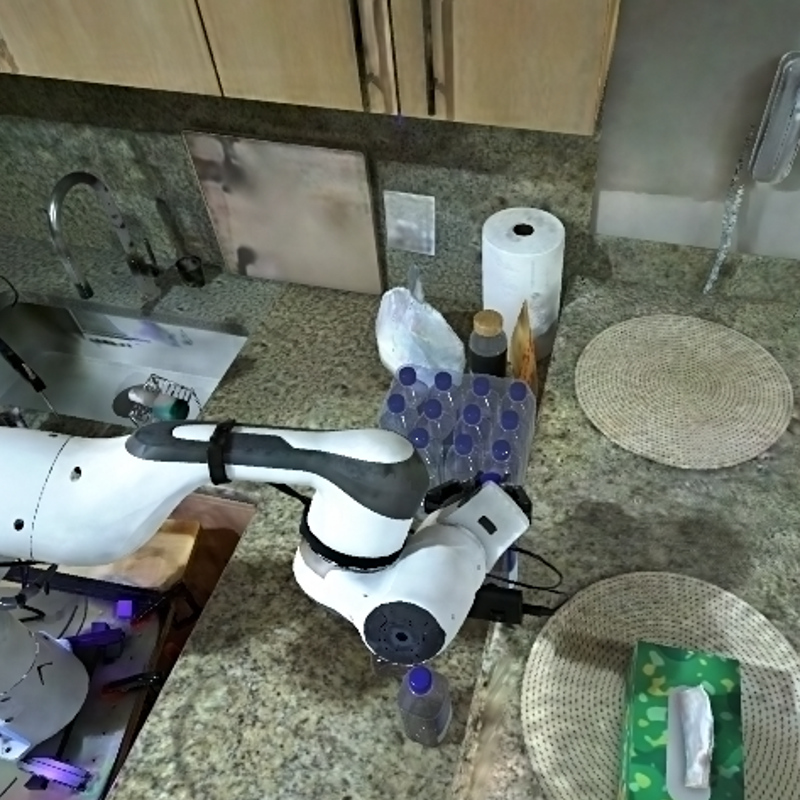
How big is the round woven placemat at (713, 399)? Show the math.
True span ≈ 39.1 cm
Opposite edges: (576, 365), (791, 419)
Apparent span = sqrt((791 - 576)^2 + (419 - 365)^2) = 222 px
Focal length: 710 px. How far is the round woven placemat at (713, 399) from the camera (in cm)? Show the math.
Distance = focal length * true span / apparent span = 710 * 39.1 / 222 = 125.0 cm
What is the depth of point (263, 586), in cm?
116.4
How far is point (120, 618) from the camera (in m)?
1.249
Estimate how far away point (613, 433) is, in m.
1.220
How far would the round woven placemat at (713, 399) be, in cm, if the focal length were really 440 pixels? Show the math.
Distance = focal length * true span / apparent span = 440 * 39.1 / 222 = 77.5 cm
